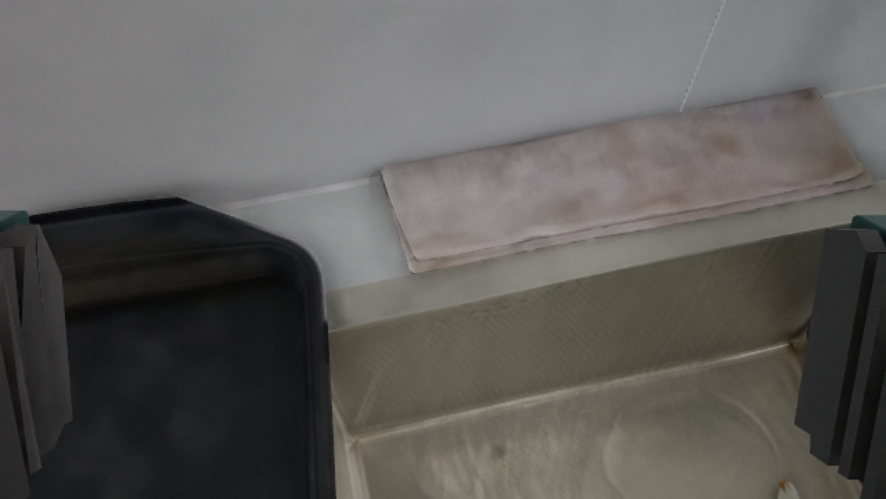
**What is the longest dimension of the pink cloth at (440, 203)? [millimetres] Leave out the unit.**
277

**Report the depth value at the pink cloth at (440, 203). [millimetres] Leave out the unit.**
439

